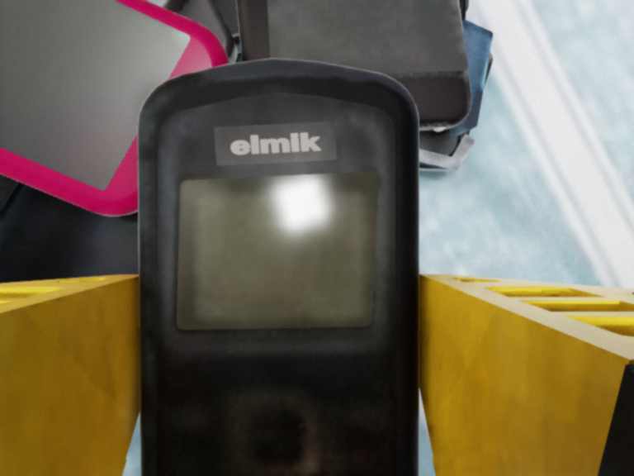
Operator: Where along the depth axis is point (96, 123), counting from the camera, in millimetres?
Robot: Around 133 mm.
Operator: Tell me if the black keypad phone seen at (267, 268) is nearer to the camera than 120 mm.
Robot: Yes
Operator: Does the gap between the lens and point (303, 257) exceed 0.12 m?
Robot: No
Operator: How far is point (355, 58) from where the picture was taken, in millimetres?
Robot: Estimated at 158 mm.
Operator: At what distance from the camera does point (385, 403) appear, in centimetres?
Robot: That's 9 cm.
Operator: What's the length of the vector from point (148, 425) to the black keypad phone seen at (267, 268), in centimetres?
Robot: Close to 3 cm.
